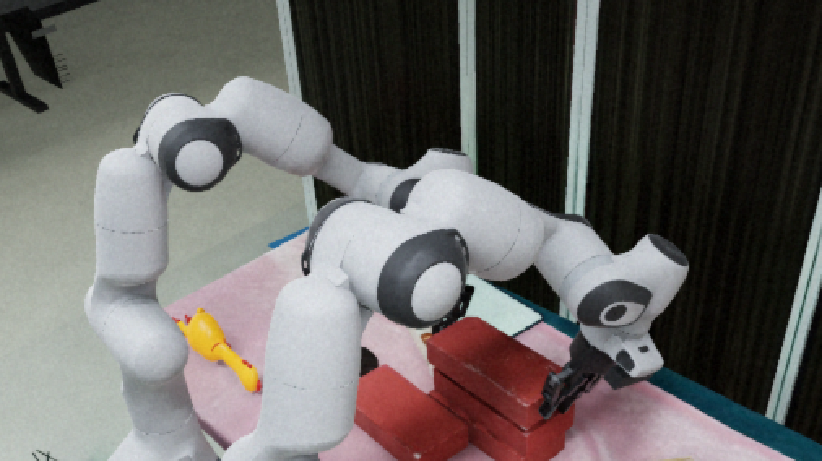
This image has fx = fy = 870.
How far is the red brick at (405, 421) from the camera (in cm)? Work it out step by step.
True span ≈ 12.8 cm
Edges: (383, 448), (427, 396)
Apparent span = √((427 - 383)² + (448 - 396)²) = 68 px
Distance = focal length · true span / apparent span = 870 · 12.8 / 68 = 163.8 cm
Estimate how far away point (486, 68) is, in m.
2.179
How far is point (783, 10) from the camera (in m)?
1.460
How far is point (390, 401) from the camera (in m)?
1.627
